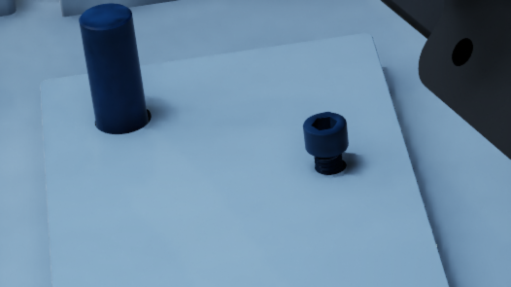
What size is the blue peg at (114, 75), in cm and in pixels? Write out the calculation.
True size ≈ 4.0 cm
Edge pixels: (103, 4), (124, 134)
Apparent size = sqrt((124 - 103)^2 + (134 - 4)^2) = 132 px
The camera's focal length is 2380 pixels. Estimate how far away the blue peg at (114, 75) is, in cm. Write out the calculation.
Depth = focal length * true size / apparent size = 2380 * 4.0 / 132 = 72.1 cm
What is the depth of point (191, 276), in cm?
65.0
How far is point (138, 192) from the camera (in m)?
0.689
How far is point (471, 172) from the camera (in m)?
0.702
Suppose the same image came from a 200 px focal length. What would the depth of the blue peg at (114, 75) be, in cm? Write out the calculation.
Depth = focal length * true size / apparent size = 200 * 4.0 / 132 = 6.1 cm
